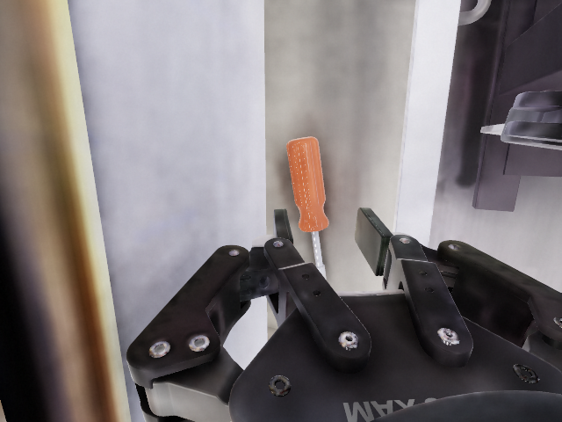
**i need the depth for the orange screwdriver at <304, 172>
I need it in mm.**
259 mm

**i need the depth for the surface at <561, 206>
I need it in mm.**
673 mm

**i need the depth for the surface at <263, 214>
I need it in mm.**
198 mm

**i need the depth for the surface at <298, 48>
I need it in mm.**
270 mm

**i need the depth for the surface at <412, 227>
I need it in mm.**
168 mm

**i need the depth for the surface at <190, 389>
I need it in mm.**
72 mm

**Depth to the surface at <138, 83>, please. I need it in mm.**
94 mm

